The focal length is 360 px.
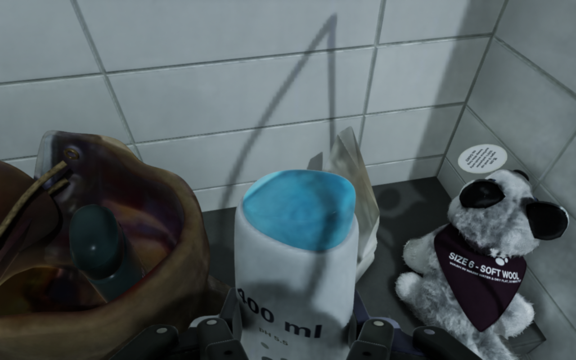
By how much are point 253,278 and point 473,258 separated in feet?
0.714

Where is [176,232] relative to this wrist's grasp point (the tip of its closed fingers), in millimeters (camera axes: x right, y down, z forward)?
(-77, -32, 45)

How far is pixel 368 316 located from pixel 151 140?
266 mm

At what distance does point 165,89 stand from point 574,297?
14.70 inches

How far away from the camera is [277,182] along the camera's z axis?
133mm

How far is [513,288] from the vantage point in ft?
0.929

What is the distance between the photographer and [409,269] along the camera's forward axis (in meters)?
0.371

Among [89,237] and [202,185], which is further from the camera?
[202,185]

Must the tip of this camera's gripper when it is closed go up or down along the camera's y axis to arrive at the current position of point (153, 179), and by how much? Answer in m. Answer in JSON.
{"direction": "up", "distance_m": 0.067}

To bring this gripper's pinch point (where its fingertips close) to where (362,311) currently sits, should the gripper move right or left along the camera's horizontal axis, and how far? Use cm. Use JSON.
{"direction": "right", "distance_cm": 3.0}

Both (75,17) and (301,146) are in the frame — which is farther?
(301,146)

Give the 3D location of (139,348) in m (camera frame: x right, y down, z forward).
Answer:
(-0.052, 0.059, 0.128)

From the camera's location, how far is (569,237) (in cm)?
28.4

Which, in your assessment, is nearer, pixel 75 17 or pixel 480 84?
pixel 75 17

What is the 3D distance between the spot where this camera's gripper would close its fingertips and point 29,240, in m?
0.168

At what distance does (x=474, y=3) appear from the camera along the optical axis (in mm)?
306

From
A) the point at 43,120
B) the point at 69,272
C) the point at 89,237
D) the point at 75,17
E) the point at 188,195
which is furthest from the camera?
the point at 69,272

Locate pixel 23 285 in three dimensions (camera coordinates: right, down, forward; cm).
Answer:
(-23.7, 9.5, 32.4)

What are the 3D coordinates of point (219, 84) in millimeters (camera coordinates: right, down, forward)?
(-60, -83, 316)

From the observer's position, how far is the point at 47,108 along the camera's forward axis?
0.302 metres

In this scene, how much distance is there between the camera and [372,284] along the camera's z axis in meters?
0.360

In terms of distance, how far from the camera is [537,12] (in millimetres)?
283

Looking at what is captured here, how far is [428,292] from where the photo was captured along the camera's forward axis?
0.994 ft

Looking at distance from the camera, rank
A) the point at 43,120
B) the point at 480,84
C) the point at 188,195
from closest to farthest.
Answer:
the point at 188,195 → the point at 43,120 → the point at 480,84

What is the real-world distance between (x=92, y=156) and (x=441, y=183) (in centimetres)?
38.9

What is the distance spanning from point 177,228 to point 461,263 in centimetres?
22.1

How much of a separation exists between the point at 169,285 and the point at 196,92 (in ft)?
0.629
